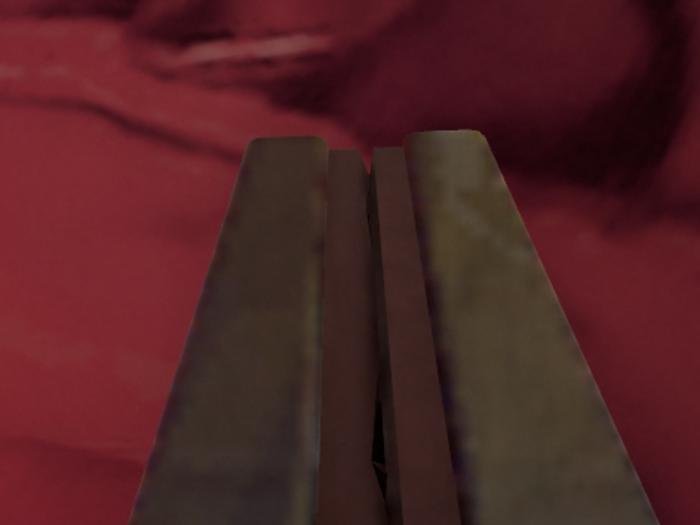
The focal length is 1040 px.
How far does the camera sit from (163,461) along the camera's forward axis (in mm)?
38

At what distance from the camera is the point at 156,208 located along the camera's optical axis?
0.11 meters

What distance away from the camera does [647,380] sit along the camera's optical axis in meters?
0.11

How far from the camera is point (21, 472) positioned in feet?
0.38

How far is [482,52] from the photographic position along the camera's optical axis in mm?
109

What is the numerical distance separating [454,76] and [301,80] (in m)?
0.02

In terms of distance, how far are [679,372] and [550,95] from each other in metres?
0.03

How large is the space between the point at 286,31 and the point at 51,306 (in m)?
0.04

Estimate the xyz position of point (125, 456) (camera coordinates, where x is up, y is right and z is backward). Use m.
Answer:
(-0.021, -0.025, -0.115)

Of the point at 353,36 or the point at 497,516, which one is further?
the point at 353,36

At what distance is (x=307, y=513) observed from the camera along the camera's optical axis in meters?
0.04

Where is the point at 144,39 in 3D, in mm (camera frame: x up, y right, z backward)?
(24, -22, -111)

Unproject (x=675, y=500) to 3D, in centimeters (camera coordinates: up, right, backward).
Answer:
(-2.5, 3.4, -11.1)

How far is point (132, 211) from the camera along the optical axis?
0.364 feet

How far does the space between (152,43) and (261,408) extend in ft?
0.26

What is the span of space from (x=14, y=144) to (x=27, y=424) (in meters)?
0.03

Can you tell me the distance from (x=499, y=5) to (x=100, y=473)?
0.221ft

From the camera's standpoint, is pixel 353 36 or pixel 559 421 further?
pixel 353 36

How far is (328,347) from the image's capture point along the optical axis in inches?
1.82

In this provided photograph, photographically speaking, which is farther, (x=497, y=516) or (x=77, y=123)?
(x=77, y=123)

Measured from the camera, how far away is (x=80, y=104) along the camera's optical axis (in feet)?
0.36
